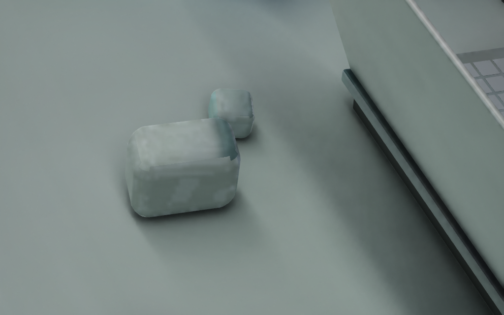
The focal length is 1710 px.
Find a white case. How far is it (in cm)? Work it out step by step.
Location: (196, 153)
Opposite edges: (125, 174), (240, 158)
Apparent size = √((240 - 125)² + (174 - 158)²) = 116 px
Real size ≈ 7.6 cm
Distance from the camera = focal length × real size / apparent size = 1710 × 7.6 / 116 = 112.0 cm
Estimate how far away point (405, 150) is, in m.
1.166
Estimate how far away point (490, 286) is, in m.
1.081
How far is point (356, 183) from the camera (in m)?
1.178
